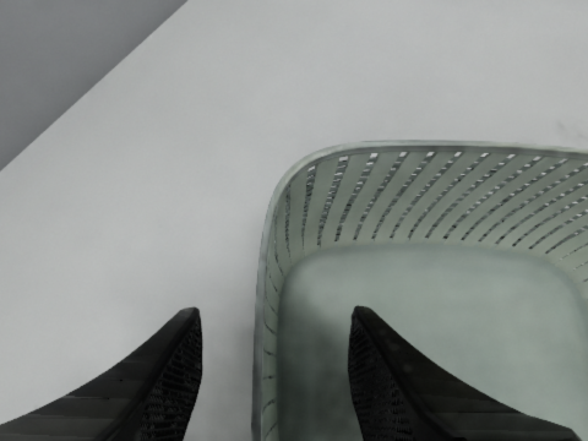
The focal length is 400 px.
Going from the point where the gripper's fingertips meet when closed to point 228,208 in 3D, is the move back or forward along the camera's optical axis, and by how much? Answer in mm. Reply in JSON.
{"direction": "forward", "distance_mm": 99}

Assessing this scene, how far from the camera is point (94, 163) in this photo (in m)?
0.223

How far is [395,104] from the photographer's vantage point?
26.9 centimetres

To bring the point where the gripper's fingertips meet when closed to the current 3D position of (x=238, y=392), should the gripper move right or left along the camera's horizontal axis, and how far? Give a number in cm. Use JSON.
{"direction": "left", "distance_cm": 2.2}

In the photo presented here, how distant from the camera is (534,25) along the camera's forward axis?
12.53 inches

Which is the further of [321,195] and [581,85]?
[581,85]

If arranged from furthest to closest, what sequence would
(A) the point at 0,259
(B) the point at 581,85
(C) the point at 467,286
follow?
1. (B) the point at 581,85
2. (C) the point at 467,286
3. (A) the point at 0,259

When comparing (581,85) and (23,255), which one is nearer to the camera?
(23,255)

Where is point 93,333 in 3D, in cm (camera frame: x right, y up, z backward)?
(-9.7, -5.5, -19.3)

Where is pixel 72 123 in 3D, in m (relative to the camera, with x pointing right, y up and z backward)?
(-0.128, 0.056, -0.229)

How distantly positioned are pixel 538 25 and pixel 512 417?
1.156 feet

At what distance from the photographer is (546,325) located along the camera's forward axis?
228 millimetres

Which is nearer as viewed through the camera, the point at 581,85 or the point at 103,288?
the point at 103,288

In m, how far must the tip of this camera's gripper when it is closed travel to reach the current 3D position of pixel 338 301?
0.092

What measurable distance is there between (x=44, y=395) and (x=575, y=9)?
457 millimetres

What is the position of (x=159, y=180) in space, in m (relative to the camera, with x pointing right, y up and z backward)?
(-0.076, 0.023, -0.225)

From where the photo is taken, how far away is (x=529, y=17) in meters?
0.320

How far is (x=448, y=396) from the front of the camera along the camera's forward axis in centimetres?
7.5

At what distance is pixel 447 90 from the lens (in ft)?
0.922

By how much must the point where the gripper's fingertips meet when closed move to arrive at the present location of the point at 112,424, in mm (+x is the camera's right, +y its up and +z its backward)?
(-23, 4, 64)

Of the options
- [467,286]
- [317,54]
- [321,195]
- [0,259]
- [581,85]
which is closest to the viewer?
[321,195]

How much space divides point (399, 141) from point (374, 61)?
0.162 meters

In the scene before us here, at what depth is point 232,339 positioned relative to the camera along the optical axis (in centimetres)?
20.1

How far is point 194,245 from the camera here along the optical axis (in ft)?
0.706

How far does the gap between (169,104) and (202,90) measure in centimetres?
2.3

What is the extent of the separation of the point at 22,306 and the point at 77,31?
14.3 cm

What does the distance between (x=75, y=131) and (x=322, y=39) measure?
17.2cm
